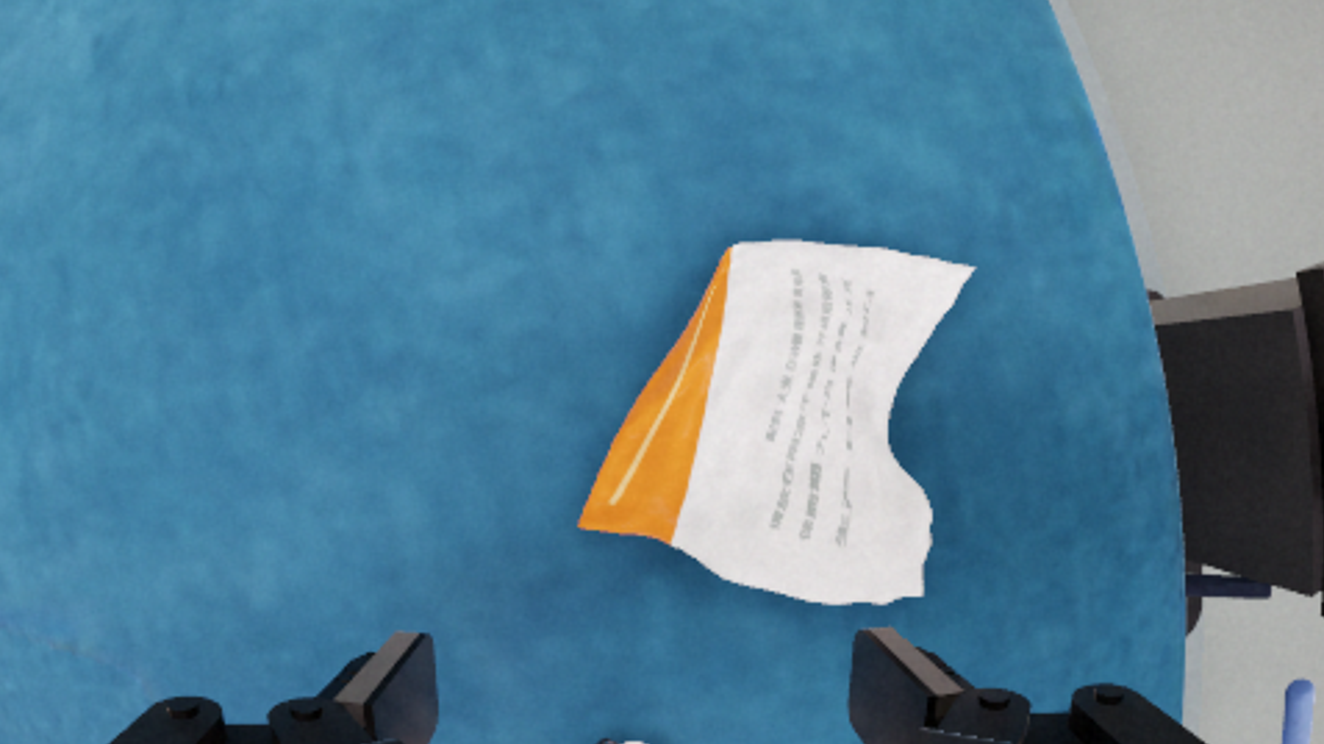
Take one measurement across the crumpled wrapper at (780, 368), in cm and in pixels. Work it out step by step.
Real size: about 9.6 cm
Edges: (746, 585), (800, 241)
Apparent size = sqrt((800 - 746)^2 + (585 - 241)^2) = 348 px
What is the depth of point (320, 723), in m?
0.084
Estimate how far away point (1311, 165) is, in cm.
96.8
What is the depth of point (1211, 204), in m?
0.963
